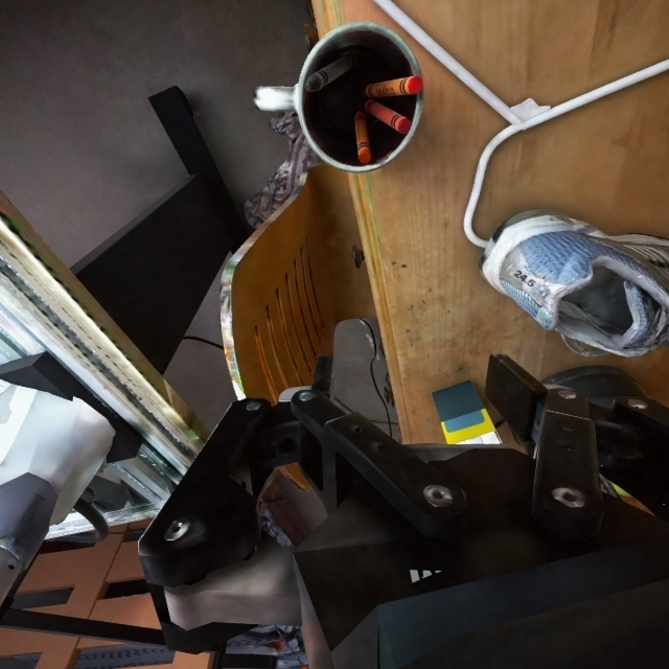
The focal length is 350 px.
Relative to the camera, the grey blue sneaker @ (552, 280) sits at a depth of 27.1 cm.
Relative to the camera, the red orange crayon @ (400, 122) sits at a depth of 21.1 cm.
Relative to the camera, the spot at pixel (347, 124) sits at a depth of 28.0 cm.
Relative to the camera, the grey crayon @ (320, 76) sits at a depth of 20.1 cm.
Relative to the camera, the white hanger @ (534, 116) sits at a depth of 28.2 cm.
Relative to the camera, the spot at pixel (177, 424) sits at a depth of 50.9 cm.
